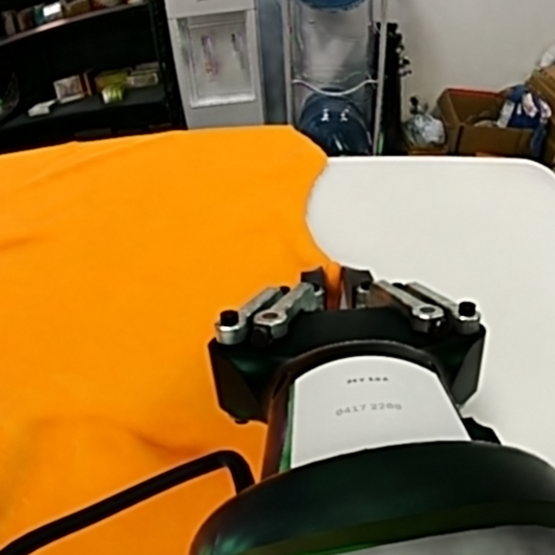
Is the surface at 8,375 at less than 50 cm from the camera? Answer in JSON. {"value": true}
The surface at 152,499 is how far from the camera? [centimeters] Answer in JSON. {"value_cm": 15.9}
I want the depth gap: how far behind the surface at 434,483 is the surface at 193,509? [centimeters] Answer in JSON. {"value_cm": 12.0}
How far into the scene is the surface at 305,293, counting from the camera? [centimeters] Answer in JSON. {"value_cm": 14.8}
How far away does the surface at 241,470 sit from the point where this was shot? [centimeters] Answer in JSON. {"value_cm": 8.7}
